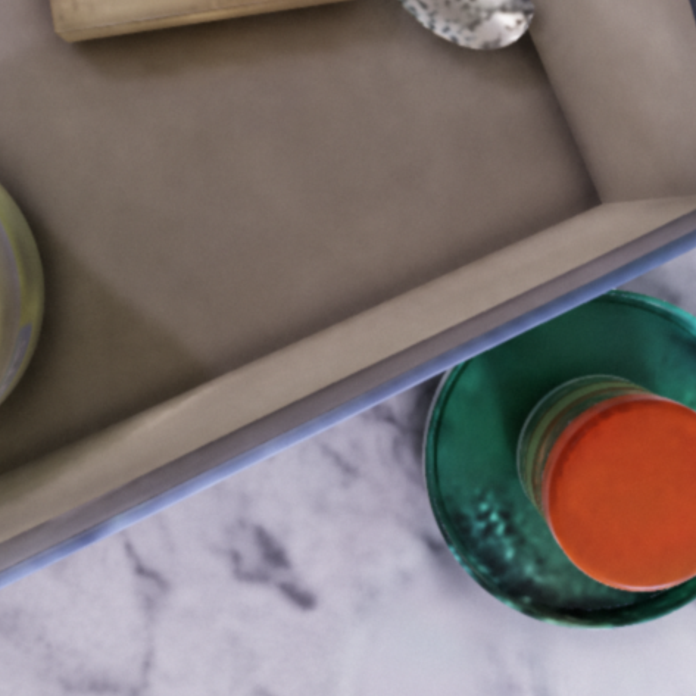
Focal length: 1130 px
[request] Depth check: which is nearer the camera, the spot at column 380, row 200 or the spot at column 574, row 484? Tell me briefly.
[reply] It looks like the spot at column 574, row 484 is nearer.
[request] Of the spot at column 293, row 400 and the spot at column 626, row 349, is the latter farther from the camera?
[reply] yes
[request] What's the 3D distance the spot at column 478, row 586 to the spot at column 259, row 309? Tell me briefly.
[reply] The distance is about 96 millimeters.
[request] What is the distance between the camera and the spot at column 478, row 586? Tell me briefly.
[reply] That's 311 millimeters.
